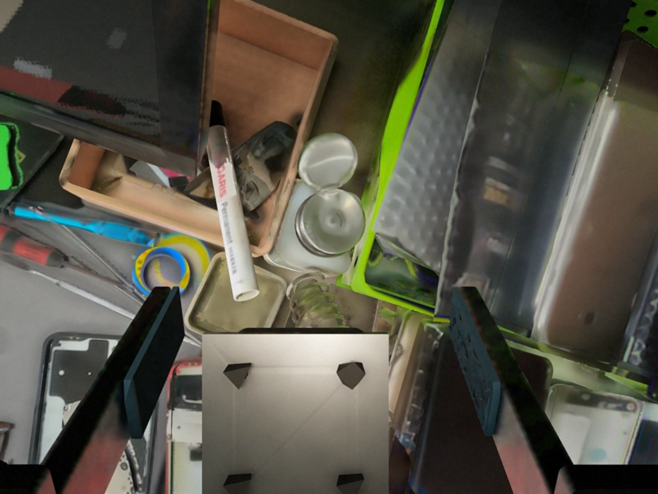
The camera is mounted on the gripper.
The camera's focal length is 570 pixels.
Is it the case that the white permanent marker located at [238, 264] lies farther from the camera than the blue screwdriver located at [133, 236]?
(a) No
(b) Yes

(a) No

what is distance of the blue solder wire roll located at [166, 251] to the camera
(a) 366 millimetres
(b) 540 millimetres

(a) 366 millimetres

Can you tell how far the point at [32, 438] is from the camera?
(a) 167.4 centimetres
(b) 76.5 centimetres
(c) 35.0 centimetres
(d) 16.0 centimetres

(c) 35.0 centimetres

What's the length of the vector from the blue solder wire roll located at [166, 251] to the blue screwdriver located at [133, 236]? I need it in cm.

2.4 centimetres

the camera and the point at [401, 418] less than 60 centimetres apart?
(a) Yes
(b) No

(a) Yes

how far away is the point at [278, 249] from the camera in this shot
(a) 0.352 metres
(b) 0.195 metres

(a) 0.352 metres

